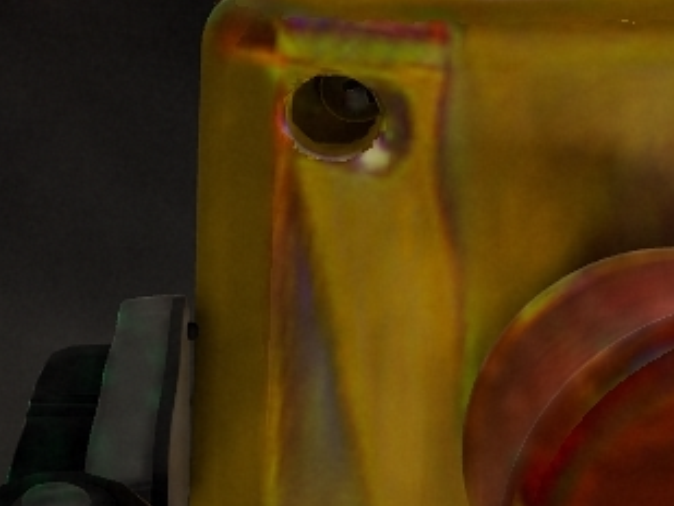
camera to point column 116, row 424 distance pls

0.128 m.

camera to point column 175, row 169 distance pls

0.272 m.

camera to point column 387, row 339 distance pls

0.145 m.

